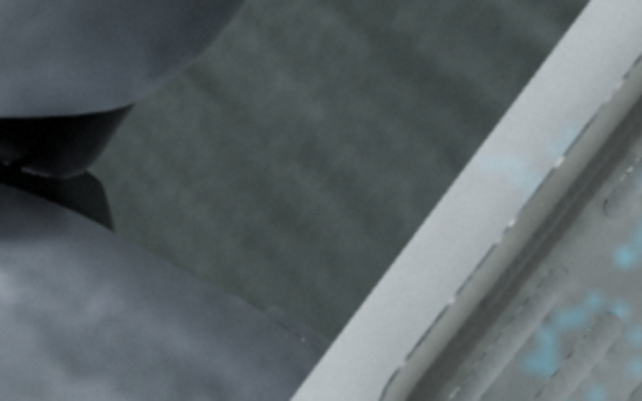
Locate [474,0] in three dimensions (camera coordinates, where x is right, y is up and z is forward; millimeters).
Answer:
(118, 154, 1270)

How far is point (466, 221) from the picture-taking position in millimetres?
273

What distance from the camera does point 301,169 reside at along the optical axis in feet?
4.365

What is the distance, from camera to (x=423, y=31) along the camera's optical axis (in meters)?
1.294

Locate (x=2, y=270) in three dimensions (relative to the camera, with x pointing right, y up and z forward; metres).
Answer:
(-0.077, -0.017, 0.391)

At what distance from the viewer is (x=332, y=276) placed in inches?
49.94

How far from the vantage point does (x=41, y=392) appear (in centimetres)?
39.5

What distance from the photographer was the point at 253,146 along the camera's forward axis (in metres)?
1.378

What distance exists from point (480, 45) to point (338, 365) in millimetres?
988

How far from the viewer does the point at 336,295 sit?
1259mm

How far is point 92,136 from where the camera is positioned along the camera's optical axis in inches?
16.40

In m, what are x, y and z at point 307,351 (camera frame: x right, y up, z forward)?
(-0.004, -0.042, 0.454)

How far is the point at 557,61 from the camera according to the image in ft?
0.892
